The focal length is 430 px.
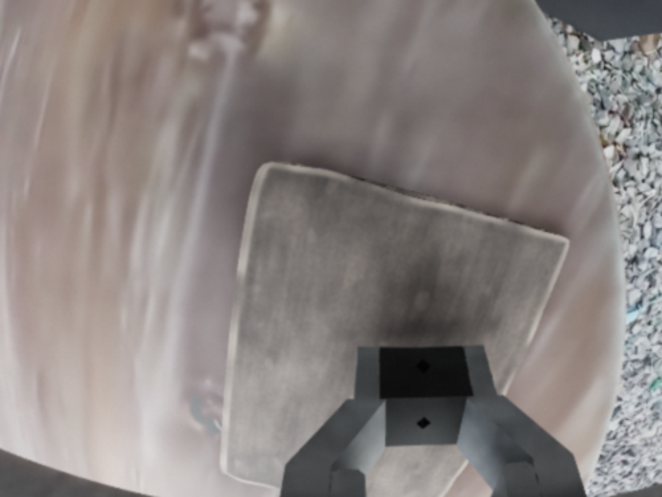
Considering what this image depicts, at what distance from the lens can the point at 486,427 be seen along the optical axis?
0.246ft

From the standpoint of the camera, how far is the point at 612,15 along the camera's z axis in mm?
385

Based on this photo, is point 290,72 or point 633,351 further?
point 633,351

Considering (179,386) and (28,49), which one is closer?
(28,49)

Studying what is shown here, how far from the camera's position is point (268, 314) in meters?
0.109

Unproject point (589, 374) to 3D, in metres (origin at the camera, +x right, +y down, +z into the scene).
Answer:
(0.077, 0.039, 0.110)

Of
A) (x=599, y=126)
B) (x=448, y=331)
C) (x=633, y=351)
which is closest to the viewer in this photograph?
(x=448, y=331)

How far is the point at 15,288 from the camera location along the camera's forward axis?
12.1cm

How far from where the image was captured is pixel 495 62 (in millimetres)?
83

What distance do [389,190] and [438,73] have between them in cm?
2.8

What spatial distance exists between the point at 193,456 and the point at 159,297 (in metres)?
0.064

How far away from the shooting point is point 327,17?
84 mm

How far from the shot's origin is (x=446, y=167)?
93 mm

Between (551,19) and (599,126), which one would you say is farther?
(599,126)

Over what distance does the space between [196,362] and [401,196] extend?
0.248 ft

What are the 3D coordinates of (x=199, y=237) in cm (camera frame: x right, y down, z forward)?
(-3.3, -0.2, 10.6)

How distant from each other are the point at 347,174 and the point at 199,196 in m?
0.036

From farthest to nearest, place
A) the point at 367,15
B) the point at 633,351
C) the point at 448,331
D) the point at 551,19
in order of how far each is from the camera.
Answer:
the point at 633,351 > the point at 551,19 > the point at 448,331 > the point at 367,15

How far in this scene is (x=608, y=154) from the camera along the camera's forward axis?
0.565 meters

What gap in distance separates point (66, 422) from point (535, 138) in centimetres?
18.7

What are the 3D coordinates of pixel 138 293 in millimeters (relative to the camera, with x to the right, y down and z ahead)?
(-54, 13, 114)

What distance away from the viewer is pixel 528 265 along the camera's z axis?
9.7cm

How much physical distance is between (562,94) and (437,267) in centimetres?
5.0
